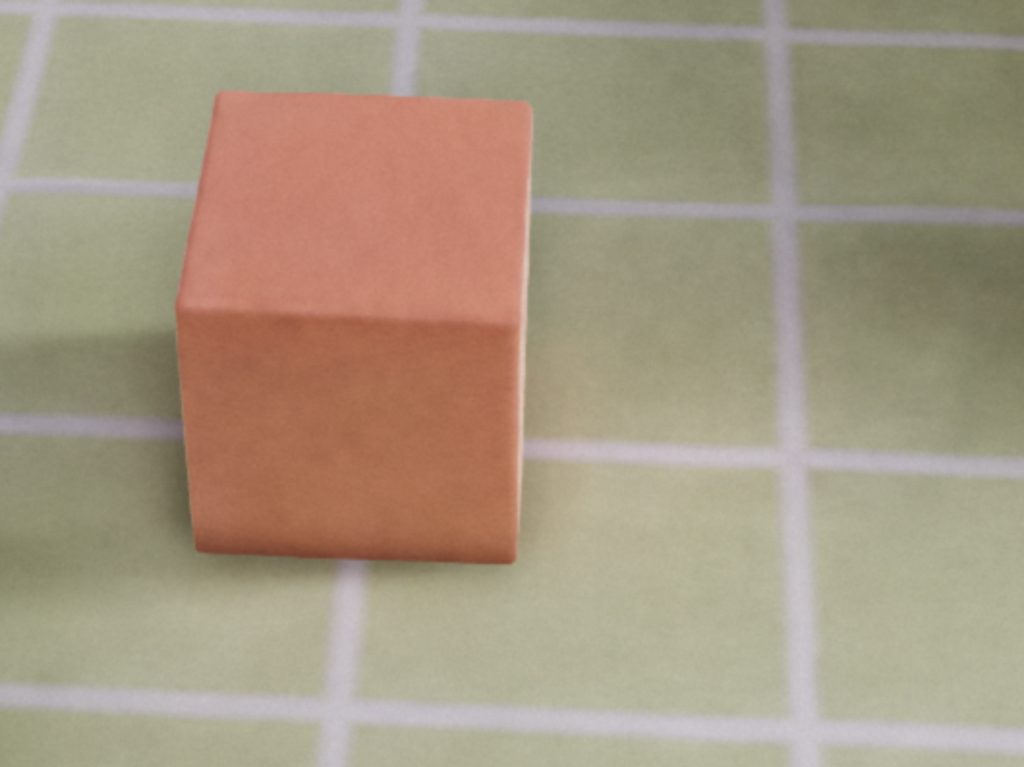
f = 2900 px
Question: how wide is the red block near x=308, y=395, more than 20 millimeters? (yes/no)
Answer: yes

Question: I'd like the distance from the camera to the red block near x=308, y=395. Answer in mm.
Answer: 292 millimeters

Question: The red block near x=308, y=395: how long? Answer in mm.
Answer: 49 millimeters

